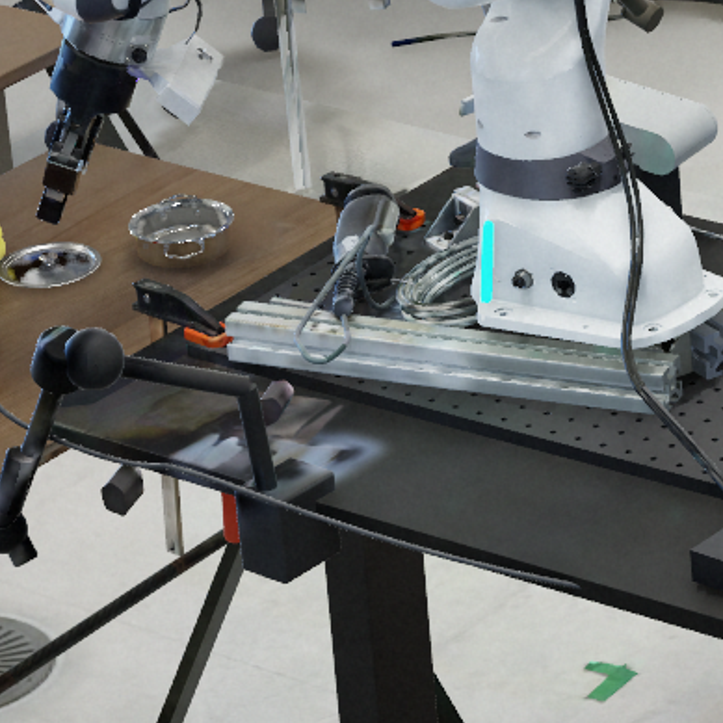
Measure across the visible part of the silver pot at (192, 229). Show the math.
Actual size ≈ 9.4 cm
Edges: (130, 230), (230, 230)
Size in the image = 230 − 130 = 100 px
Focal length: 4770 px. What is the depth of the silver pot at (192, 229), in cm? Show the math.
Distance from the camera = focal length × actual size / size in the image = 4770 × 9.4 / 100 = 448.4 cm
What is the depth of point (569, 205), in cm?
391.8
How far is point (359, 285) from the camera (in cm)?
409.3
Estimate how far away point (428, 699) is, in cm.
435.1
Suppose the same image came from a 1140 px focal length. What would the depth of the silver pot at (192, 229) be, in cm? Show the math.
Distance from the camera = focal length × actual size / size in the image = 1140 × 9.4 / 100 = 107.2 cm
